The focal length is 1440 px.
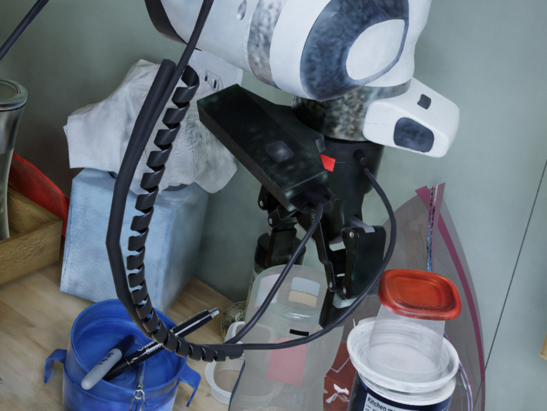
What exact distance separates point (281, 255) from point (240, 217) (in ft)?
0.887

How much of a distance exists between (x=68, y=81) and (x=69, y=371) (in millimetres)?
436

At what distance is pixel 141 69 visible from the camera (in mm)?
1463

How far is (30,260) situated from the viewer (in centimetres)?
149.3

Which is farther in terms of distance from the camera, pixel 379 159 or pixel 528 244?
pixel 528 244

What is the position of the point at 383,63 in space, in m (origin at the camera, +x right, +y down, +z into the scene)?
(0.078, -0.100, 1.013)

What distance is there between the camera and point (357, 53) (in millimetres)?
979

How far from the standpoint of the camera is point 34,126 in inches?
65.45

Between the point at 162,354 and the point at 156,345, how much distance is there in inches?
1.65

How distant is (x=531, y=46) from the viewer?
1226 mm

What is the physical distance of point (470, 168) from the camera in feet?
4.269

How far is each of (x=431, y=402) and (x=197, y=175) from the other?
33.4 cm

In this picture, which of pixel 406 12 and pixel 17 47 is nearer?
pixel 406 12

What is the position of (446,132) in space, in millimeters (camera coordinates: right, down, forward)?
(130, -55, 1081)

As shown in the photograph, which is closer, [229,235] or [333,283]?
[333,283]

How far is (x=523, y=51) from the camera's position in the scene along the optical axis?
1232 mm

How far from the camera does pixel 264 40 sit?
975mm
